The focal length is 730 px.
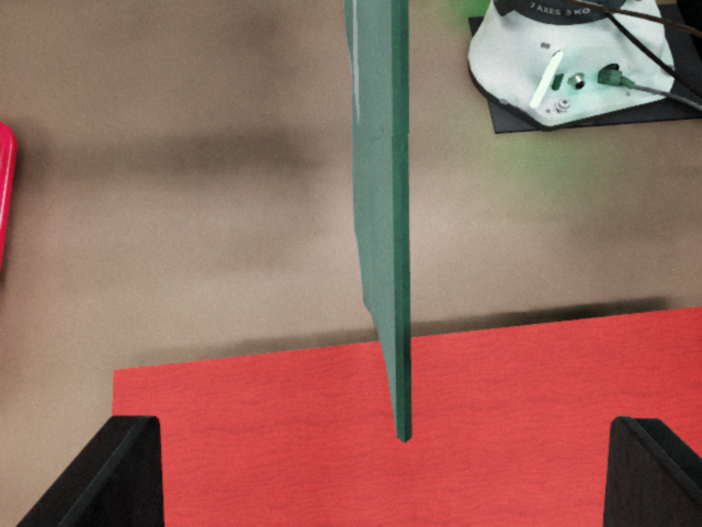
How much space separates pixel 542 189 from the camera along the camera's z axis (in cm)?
75.3

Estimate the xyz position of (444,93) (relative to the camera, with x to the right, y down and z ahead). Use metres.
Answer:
(0.105, -0.189, 0.813)

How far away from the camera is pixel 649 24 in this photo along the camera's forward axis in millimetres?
737

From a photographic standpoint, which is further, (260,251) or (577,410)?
(260,251)

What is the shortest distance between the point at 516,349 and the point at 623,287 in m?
0.175

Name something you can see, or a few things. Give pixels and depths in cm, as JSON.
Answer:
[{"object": "green sheet", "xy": [377, 66], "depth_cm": 25.3}]

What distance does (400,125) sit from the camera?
176 mm

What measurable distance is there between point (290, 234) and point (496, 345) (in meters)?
0.243

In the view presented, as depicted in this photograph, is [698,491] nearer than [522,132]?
Yes

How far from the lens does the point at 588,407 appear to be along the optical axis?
568mm

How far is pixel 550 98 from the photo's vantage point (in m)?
0.773

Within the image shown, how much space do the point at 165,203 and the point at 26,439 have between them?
25.8cm

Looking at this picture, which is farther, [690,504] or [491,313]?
[491,313]

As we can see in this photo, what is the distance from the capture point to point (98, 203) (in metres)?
0.742

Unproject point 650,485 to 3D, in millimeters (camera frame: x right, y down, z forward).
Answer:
(38, 28, 92)

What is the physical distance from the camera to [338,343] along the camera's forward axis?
0.672m

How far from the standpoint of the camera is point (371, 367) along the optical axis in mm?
583

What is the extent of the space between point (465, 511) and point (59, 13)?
72.7 cm
